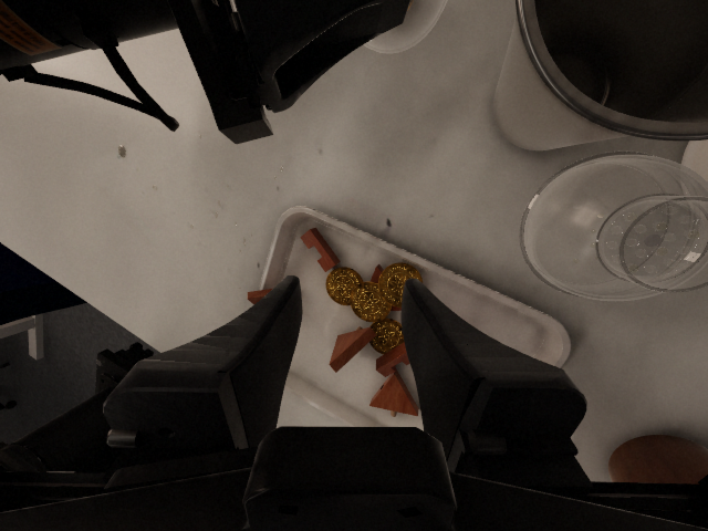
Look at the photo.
> Estimate depth: the notched wooden block at column 387, row 364. Answer in a sentence.
That's 230 millimetres.
> Is the separation between the wooden triangle at column 350, row 346 and the camera under 340 millimetres?
yes
> Work out how far the clear dome cap at column 597, row 193 is from the camera's viewpoint. Answer in a sentence.
Its depth is about 136 millimetres.
> quick q: the gold coin at column 368, row 311 under 400 millimetres from the cam?
yes
> I want to know how far the spot at column 6, row 28 is from the camera. Tell me briefly.
Close to 107 millimetres.
> Tell me how far into the scene the spot at column 74, row 75 sits, measured from the camera. Tell me briefly.
276 millimetres or so.
> I wonder if the spot at column 81, row 422 is further away from the camera than the spot at column 31, row 208.
no
> Is the spot at column 216, row 207 nearer the camera than the spot at column 498, row 147, or is it the reverse? Answer in a sentence.
The spot at column 498, row 147 is closer.
